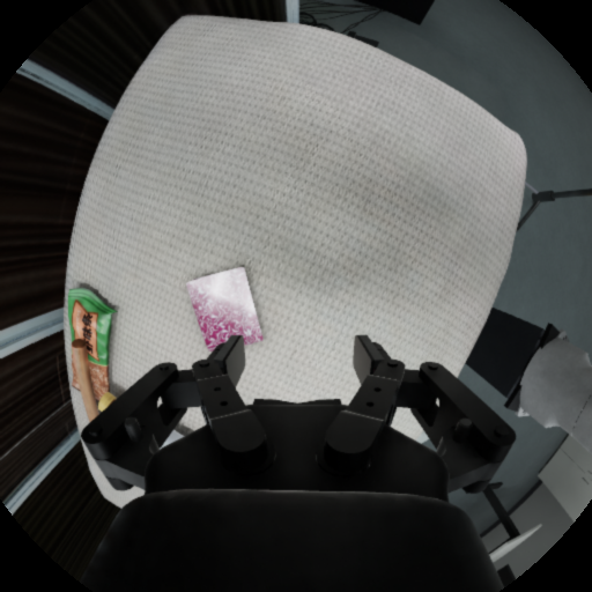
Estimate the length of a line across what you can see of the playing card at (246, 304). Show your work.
Real span ≈ 8.6 cm
Edge pixels: (236, 268), (258, 342)
Span in the image = √((258 - 236)² + (342 - 268)²) = 77 px
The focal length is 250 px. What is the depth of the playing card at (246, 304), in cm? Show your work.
Depth = focal length × real span / span in the image = 250 × 8.6 / 77 = 27.9 cm
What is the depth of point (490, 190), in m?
0.235
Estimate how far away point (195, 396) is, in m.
0.099
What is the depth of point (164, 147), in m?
0.235
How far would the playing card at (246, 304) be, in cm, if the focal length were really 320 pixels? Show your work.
Depth = focal length × real span / span in the image = 320 × 8.6 / 77 = 35.7 cm
